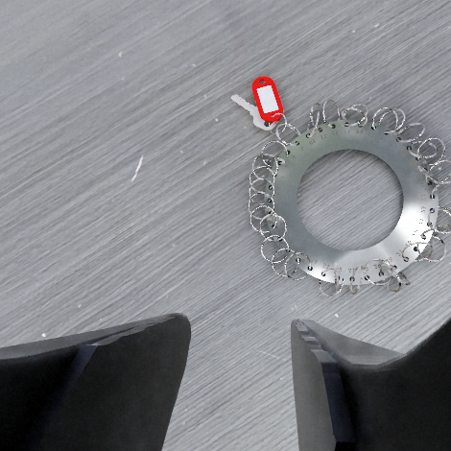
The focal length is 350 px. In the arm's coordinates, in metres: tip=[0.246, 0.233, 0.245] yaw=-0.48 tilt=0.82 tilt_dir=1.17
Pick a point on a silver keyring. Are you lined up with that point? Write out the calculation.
Silver keyring: at (345, 140)
Spot straight below the gripper: (278, 310)
Gap right in the picture ≈ 0.057 m
Gap up in the picture ≈ 0.141 m
Picture right, in the arm's axes = (cos(yaw), sin(yaw)) = (cos(-0.48), sin(-0.48)) = (0.887, -0.462)
Picture up, in the arm's axes = (-sin(yaw), cos(yaw)) = (0.462, 0.887)
Move = gap right × picture right + gap up × picture up = 0.057 × (0.887, -0.462) + 0.141 × (0.462, 0.887) = (0.116, 0.099) m
Goal = tip + move = (0.246, 0.233) + (0.116, 0.099) = (0.362, 0.332) m
Distance to move = √(0.116² + 0.099²) = 0.153 m
Lined up (within 0.02 m)? 0.153 ≥ 0.02, so no
